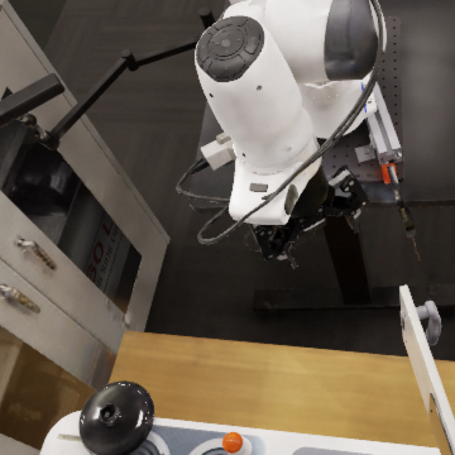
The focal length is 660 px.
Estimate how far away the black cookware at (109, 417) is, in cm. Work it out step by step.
Actual size ≈ 11.6 cm
Opposite edges: (79, 417), (154, 417)
Size in the image = 154 - 79 = 75 px
Distance from the camera = focal length × actual size / size in the image = 660 × 11.6 / 75 = 102.1 cm
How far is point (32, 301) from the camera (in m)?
1.43
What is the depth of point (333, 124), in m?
1.29
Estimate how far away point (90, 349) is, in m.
1.72
